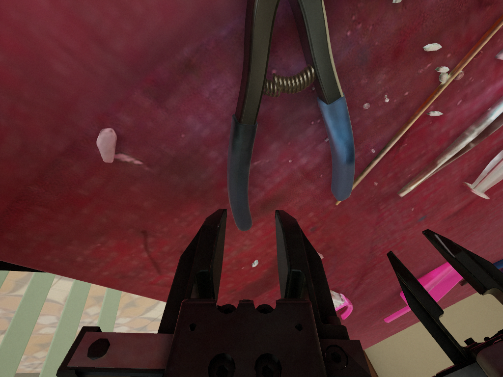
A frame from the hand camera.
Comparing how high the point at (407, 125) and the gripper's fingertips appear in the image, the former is higher.
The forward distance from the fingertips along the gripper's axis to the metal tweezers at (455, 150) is 0.06 m.
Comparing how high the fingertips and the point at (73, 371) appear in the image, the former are higher.
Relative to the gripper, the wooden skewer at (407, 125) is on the right.
